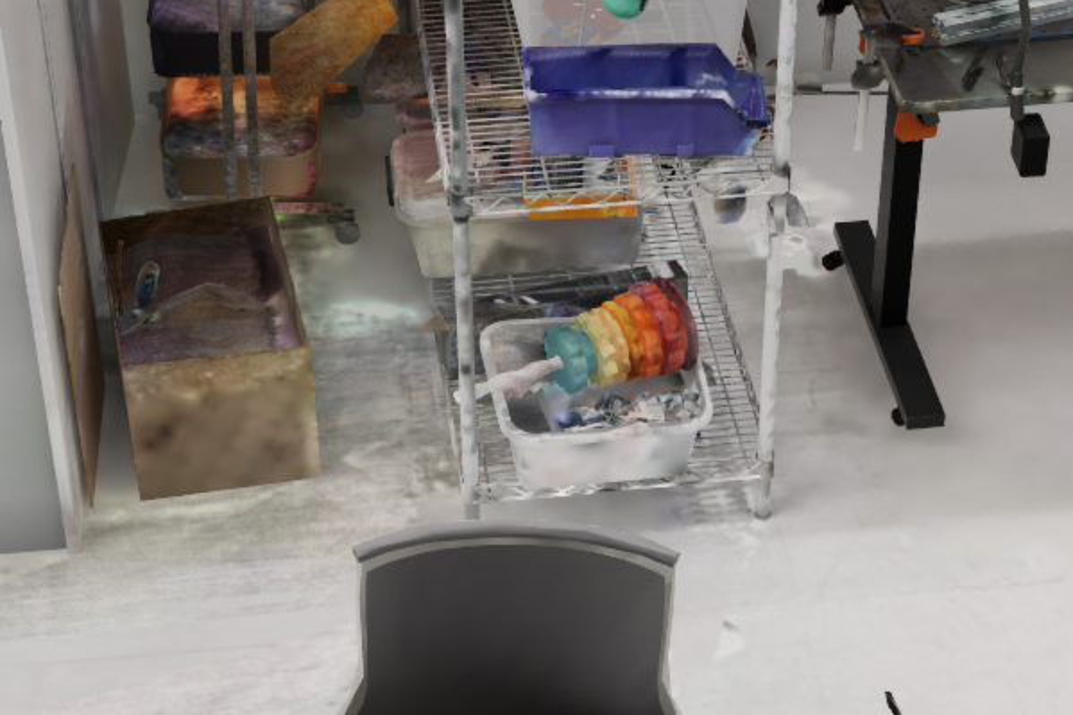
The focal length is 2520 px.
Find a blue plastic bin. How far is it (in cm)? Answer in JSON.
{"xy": [672, 119], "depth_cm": 389.5}
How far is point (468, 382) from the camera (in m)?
4.03
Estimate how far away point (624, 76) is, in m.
3.98
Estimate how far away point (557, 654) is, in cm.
311.0
